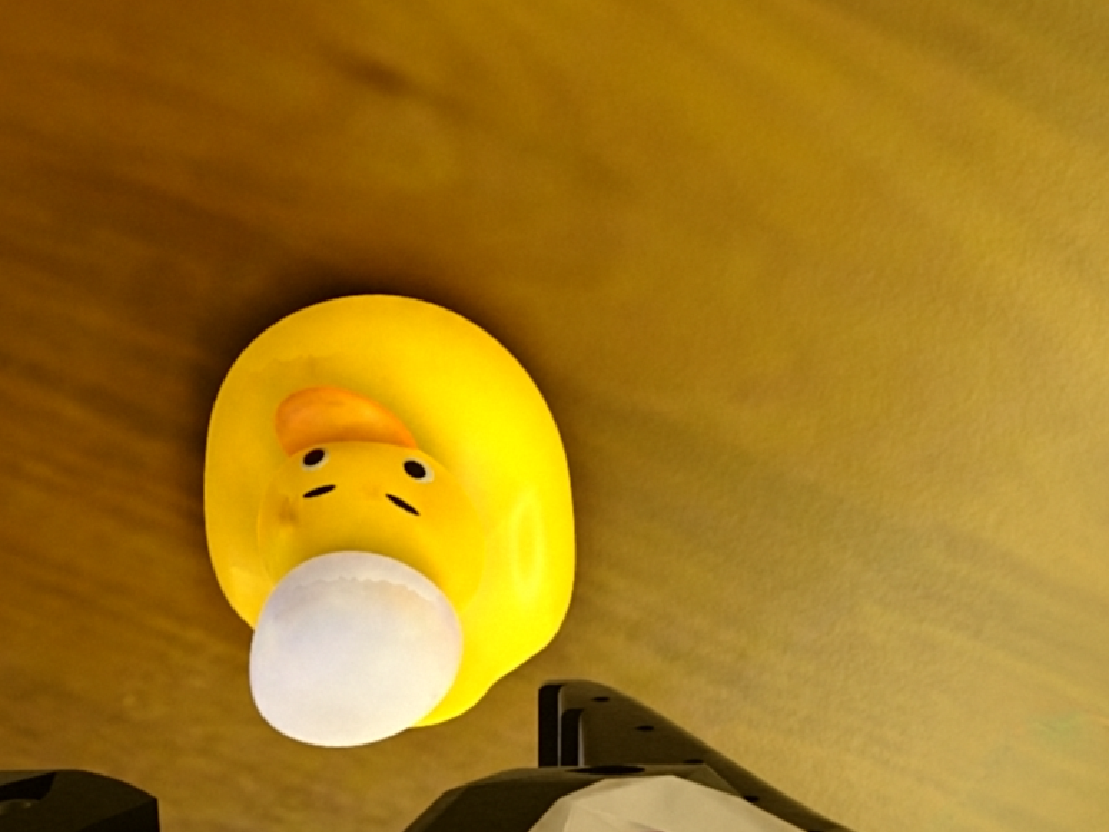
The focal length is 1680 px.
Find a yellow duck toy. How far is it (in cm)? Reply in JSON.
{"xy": [401, 562], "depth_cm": 18.9}
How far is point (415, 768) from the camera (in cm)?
25.6
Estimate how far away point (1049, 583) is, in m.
0.248
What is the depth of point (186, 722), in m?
0.254
